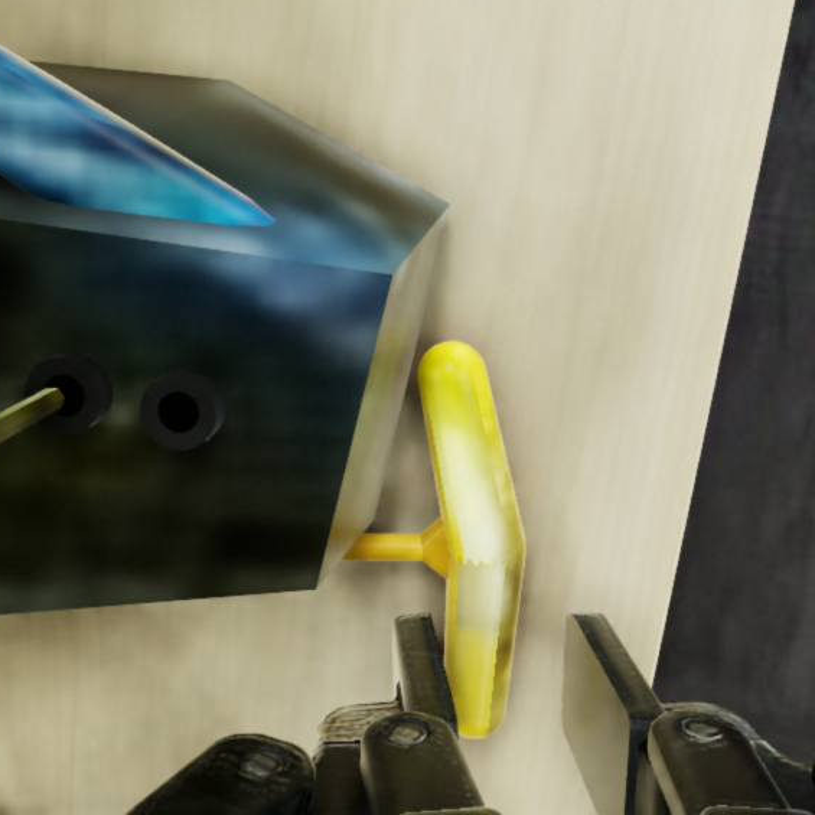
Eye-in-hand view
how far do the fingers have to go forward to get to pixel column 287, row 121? It's 0.5 cm.
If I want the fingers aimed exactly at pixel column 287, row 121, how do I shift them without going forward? 3.5 cm to the left and 9.2 cm up, roughly.
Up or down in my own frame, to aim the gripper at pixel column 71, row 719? In the tool frame, the vertical direction toward pixel column 71, row 719 is down.
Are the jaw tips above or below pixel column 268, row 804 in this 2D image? The jaw tips appear above pixel column 268, row 804 in the 2D image.
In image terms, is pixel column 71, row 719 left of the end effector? Yes.
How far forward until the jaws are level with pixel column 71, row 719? About 2.5 cm along the axis.
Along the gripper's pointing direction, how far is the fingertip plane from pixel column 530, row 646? It's 0.9 cm.
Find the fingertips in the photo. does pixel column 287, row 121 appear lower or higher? In the photo, pixel column 287, row 121 appears higher than the fingertips.
